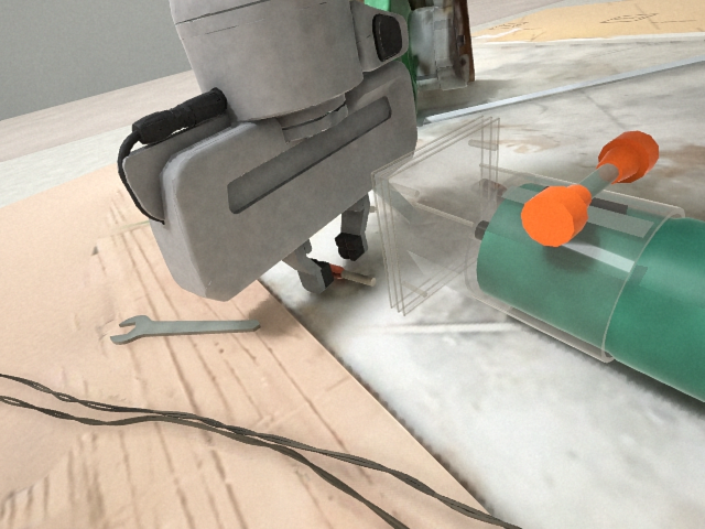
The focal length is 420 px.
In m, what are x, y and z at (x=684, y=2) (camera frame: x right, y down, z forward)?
(0.699, -0.551, 0.889)

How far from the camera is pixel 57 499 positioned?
0.579 feet

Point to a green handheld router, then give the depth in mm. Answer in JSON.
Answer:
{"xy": [534, 271], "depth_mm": 178}

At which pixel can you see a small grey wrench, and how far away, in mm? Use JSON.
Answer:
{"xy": [185, 328], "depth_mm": 255}

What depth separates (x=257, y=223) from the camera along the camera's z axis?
0.712ft

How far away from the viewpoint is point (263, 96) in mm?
197

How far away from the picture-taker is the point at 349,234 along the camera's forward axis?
0.31m

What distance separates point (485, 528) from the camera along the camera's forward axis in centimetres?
13.5

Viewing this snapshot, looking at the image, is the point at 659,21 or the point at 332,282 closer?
the point at 332,282

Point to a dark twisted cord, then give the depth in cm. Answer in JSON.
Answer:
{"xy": [353, 460], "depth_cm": 15.6}

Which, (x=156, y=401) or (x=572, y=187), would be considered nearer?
(x=572, y=187)

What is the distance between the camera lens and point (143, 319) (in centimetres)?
27.4

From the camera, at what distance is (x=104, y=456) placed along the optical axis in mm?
190

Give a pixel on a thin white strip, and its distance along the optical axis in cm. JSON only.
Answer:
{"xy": [694, 61], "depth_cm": 53.4}

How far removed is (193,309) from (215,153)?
0.12m

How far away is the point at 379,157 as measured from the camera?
286mm

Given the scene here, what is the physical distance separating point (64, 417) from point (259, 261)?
0.407 ft

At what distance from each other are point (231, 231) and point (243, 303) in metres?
0.08

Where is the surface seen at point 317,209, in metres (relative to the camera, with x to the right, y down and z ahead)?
(-0.020, -0.032, 0.250)

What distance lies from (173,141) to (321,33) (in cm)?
8.3
